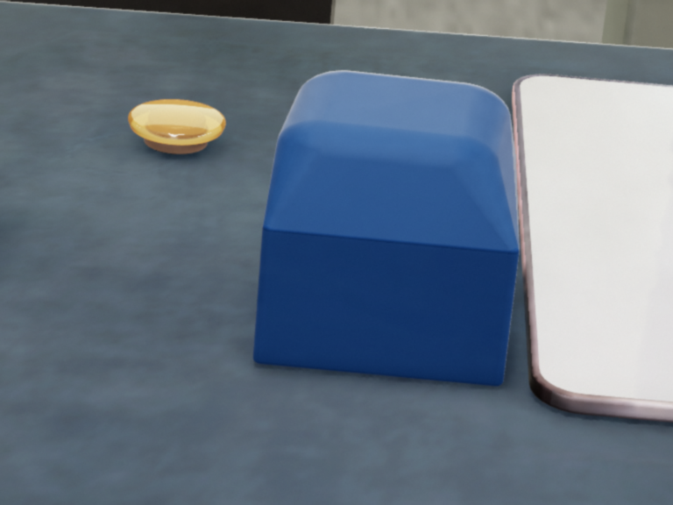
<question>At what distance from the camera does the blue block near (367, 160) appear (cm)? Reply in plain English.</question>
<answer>Approximately 60.8 cm.</answer>
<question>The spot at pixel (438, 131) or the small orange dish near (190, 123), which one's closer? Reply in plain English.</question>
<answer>It's the spot at pixel (438, 131).</answer>
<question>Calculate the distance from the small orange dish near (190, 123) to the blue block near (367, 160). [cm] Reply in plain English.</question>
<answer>Somewhere around 14.0 cm.</answer>
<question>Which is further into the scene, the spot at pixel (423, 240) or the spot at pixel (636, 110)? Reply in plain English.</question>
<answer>The spot at pixel (636, 110) is farther.</answer>
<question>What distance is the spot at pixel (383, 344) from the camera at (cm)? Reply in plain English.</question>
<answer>61.8 cm from the camera.</answer>
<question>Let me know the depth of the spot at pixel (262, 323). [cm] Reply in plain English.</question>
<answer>61.7 cm from the camera.</answer>
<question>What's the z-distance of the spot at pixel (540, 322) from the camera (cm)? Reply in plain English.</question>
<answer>Maybe 64.5 cm.</answer>
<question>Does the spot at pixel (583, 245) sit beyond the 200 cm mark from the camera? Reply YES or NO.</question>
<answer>NO</answer>
